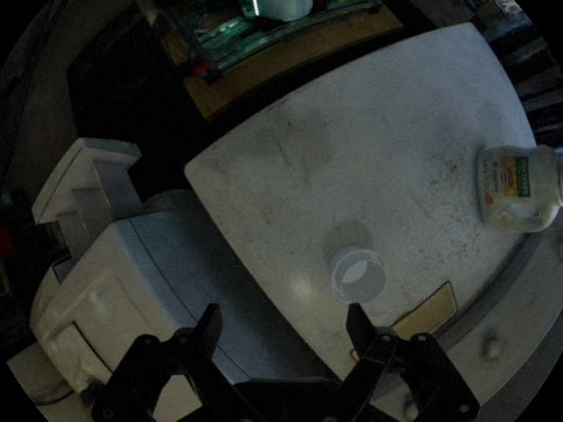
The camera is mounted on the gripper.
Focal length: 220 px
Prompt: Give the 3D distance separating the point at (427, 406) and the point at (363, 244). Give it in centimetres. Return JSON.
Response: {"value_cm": 25.9}

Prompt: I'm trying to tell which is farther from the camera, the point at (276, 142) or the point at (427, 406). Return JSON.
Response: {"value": "point at (276, 142)"}

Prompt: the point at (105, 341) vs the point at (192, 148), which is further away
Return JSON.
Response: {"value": "point at (192, 148)"}

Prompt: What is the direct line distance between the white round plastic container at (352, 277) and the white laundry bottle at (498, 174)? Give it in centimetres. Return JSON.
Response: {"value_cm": 30.0}

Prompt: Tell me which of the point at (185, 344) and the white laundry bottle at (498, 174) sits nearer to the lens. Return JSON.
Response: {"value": "point at (185, 344)"}

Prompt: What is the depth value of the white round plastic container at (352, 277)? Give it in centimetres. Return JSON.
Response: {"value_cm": 29.2}

